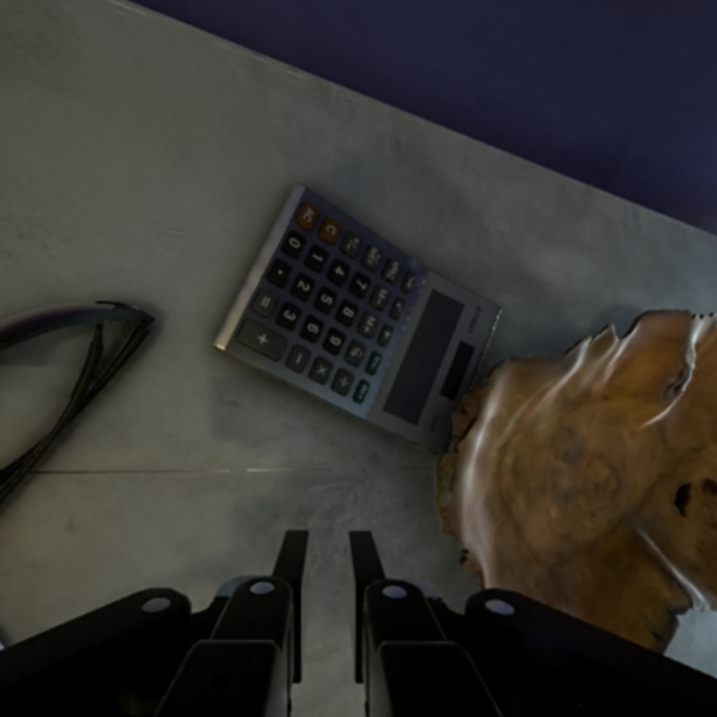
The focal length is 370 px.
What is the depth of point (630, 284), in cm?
31.4
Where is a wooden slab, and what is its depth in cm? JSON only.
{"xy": [632, 427], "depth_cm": 28.5}
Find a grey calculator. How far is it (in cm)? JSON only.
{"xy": [296, 300], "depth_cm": 19.6}
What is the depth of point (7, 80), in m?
0.161
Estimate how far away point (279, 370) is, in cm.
19.2
